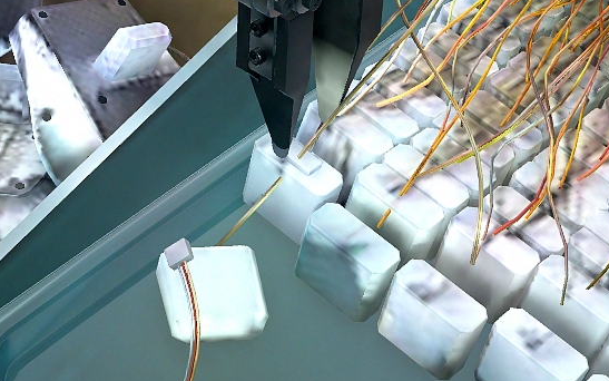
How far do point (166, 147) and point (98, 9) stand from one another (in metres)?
0.31

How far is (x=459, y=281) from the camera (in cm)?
58.3

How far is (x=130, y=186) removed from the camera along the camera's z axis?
1.964 ft

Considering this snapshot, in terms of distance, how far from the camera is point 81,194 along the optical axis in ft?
1.94

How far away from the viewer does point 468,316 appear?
54.8 cm

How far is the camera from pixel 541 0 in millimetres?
661

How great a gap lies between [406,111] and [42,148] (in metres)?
0.29

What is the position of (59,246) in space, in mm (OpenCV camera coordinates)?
(-78, 18, 574)

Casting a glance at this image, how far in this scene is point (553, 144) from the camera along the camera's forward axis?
23.56 inches

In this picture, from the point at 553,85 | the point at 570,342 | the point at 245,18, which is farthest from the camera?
the point at 553,85

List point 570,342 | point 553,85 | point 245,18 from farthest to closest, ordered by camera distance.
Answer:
point 553,85 > point 570,342 > point 245,18

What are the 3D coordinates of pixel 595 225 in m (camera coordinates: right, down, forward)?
(0.095, 0.011, 0.587)

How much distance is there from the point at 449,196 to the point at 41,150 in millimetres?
323

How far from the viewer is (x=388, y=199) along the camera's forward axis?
0.57m

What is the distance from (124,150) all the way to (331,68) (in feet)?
0.28

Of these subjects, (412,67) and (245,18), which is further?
(412,67)

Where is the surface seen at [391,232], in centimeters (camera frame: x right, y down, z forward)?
(2.8, 1.3, 57.9)

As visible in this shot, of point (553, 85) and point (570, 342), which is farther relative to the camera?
point (553, 85)

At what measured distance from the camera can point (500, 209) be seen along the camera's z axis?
1.910 ft

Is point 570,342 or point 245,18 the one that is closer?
point 245,18

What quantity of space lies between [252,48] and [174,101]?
0.10 m

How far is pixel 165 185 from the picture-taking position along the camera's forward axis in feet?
1.98
